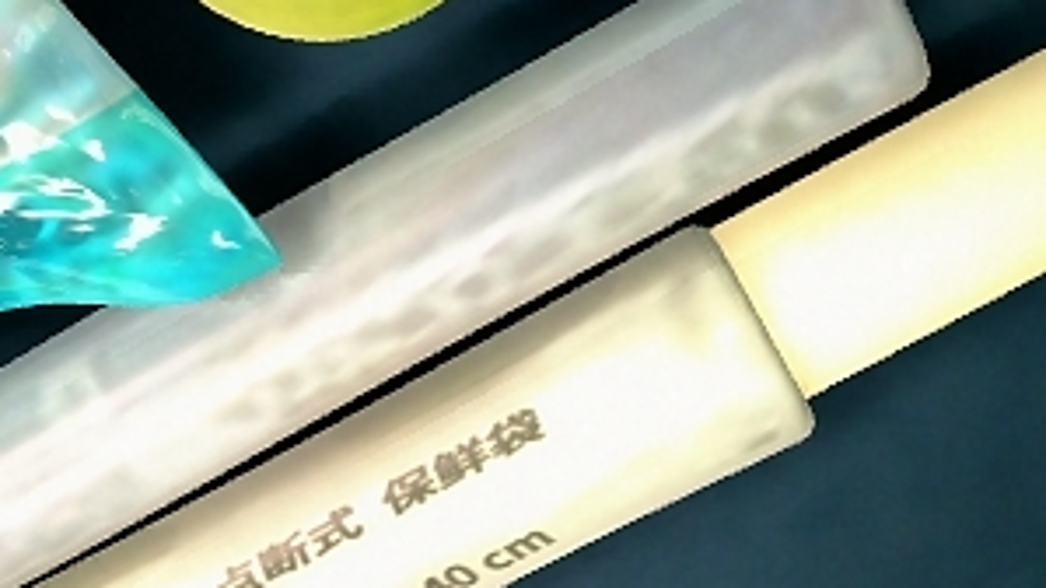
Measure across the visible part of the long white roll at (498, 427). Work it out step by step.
Real size ≈ 4.3 cm
Opposite edges: (460, 353), (565, 556)
Apparent size = sqrt((565 - 460)^2 + (556 - 353)^2) = 229 px
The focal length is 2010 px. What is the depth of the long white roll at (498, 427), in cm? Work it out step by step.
Depth = focal length * real size / apparent size = 2010 * 4.3 / 229 = 37.7 cm
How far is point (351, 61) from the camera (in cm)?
37.2
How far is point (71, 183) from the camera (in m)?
0.329
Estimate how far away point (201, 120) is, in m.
0.376
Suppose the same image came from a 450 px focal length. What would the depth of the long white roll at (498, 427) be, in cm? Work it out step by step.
Depth = focal length * real size / apparent size = 450 * 4.3 / 229 = 8.4 cm
